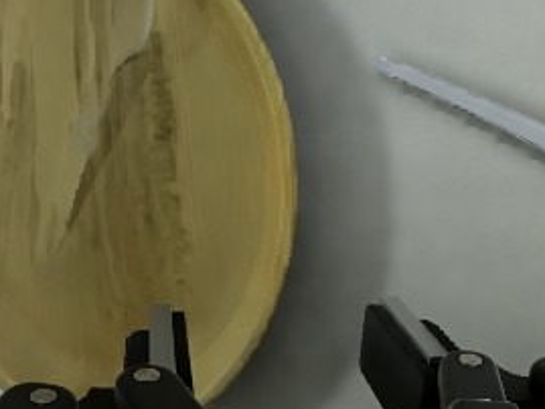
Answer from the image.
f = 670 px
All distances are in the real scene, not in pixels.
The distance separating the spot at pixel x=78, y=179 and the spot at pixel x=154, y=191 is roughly 47 mm.
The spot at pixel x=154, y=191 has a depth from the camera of 270 mm.
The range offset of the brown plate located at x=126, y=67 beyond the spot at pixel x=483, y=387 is 148 mm.
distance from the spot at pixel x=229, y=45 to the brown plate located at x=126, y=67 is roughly 55 mm
